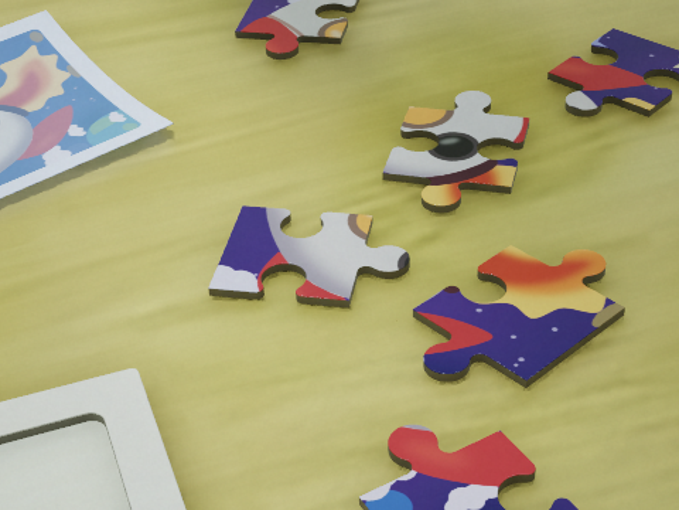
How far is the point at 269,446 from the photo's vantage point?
0.801 ft

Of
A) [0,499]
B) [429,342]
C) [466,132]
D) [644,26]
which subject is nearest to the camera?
[0,499]

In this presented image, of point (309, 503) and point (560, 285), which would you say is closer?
point (309, 503)

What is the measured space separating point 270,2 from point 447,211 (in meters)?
0.113

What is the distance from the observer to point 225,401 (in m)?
0.254

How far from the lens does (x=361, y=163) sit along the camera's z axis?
31.8 cm

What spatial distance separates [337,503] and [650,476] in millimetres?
56

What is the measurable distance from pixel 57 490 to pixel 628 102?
0.573ft

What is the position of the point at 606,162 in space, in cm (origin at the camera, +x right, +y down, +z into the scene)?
(6.3, -2.2, 31.4)

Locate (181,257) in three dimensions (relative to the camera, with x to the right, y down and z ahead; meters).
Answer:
(-0.035, 0.000, 0.291)

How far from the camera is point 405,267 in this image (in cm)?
28.1

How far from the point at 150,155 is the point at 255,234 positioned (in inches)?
1.87

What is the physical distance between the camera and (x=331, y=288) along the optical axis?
0.276m

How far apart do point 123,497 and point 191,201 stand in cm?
9.4

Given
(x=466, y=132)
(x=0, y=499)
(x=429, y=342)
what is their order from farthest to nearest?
(x=466, y=132), (x=429, y=342), (x=0, y=499)

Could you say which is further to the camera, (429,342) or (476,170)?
(476,170)

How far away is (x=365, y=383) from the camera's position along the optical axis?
0.257 meters

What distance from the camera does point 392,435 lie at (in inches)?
9.50

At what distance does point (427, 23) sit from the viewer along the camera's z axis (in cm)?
37.3

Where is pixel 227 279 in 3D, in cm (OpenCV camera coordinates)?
(-2.4, 0.5, 28.0)

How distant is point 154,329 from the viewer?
27.2cm

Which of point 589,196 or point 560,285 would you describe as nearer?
point 560,285
